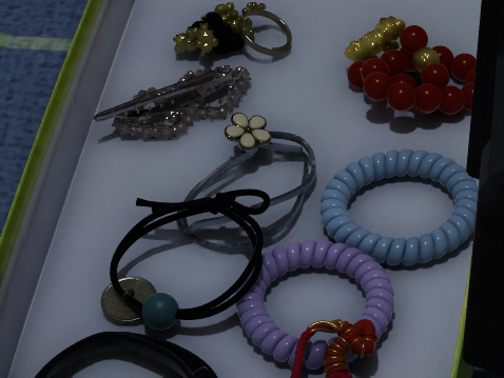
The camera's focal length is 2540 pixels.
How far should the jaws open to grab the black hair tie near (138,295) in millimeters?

Looks like 52 mm.

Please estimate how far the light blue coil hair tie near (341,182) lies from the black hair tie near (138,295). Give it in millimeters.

The distance is about 83 mm.

